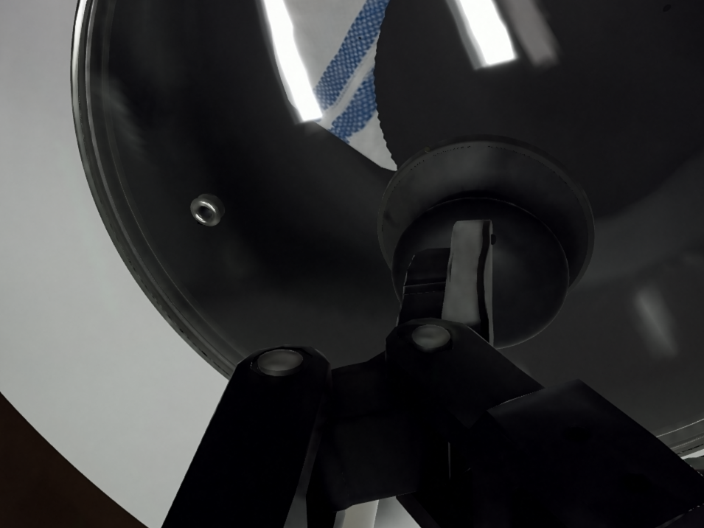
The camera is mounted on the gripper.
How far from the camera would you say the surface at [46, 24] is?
Approximately 368 millimetres

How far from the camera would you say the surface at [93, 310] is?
Approximately 463 millimetres

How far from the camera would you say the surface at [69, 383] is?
Approximately 499 millimetres

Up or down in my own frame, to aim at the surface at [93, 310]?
Down

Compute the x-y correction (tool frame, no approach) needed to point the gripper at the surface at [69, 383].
Left by 264 millimetres, then down by 208 millimetres

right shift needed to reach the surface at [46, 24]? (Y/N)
N

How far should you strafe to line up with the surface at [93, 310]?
Left by 236 millimetres

